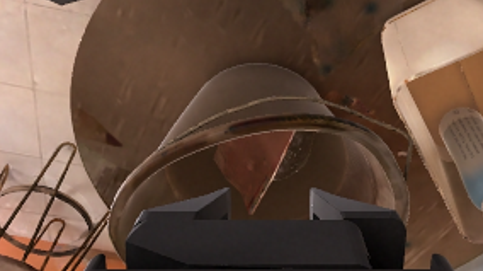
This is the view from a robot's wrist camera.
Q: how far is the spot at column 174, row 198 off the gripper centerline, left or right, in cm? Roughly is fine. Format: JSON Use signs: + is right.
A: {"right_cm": -10}
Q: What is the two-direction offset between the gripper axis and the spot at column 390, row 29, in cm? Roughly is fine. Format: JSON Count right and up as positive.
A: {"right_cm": 11, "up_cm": 6}
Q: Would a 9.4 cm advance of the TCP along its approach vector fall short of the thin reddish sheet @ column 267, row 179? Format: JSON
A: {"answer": true}
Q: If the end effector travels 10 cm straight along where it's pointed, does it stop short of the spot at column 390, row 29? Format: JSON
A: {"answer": true}
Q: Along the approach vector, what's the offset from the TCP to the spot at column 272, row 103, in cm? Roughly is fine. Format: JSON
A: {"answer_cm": 14}
